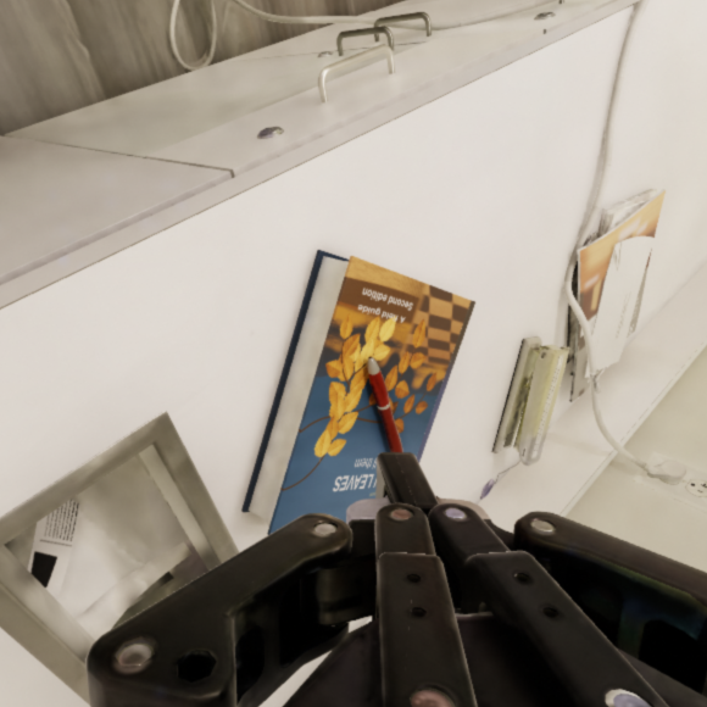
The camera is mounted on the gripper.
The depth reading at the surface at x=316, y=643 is 11 centimeters.
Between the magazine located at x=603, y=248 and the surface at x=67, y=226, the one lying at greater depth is the magazine located at x=603, y=248.
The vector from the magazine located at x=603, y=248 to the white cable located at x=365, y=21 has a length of 51 centimeters.
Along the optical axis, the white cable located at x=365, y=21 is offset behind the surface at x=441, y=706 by 80 centimeters.
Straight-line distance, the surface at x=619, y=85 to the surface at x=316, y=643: 76 centimeters.
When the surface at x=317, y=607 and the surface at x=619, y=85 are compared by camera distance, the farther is the surface at x=619, y=85.
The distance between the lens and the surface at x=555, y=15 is 70 centimeters.
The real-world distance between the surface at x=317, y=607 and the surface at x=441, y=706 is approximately 5 centimeters.
